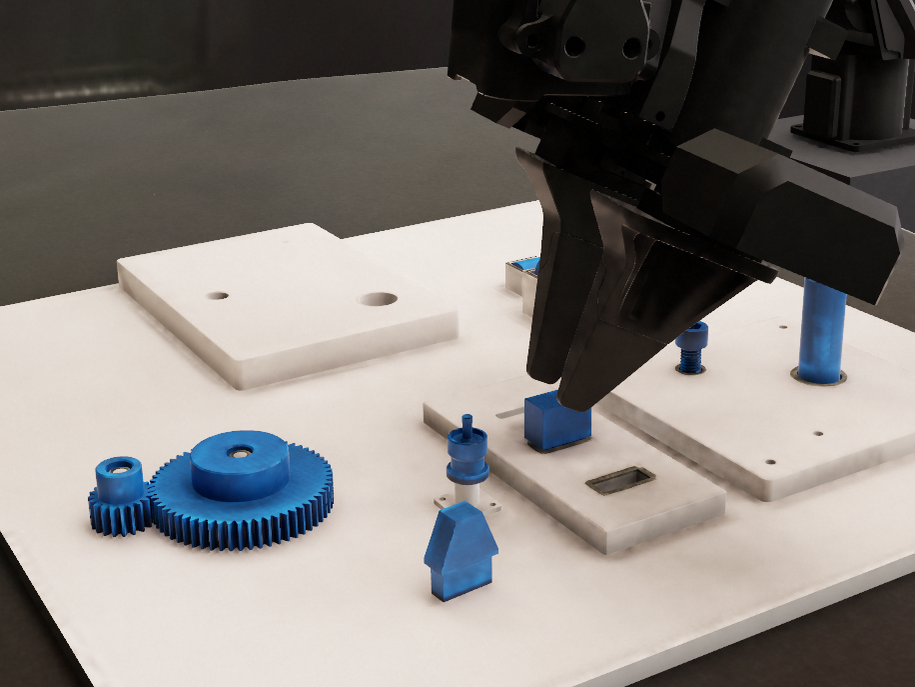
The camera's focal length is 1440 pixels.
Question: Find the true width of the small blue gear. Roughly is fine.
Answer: Looks like 2 cm.

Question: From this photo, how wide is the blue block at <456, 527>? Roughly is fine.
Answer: Something like 2 cm.

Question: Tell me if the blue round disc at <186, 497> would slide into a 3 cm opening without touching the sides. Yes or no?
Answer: No.

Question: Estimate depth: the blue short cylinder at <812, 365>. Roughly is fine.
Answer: 55 cm.

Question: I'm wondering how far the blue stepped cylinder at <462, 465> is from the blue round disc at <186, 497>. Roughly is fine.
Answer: Around 9 cm, point to point.

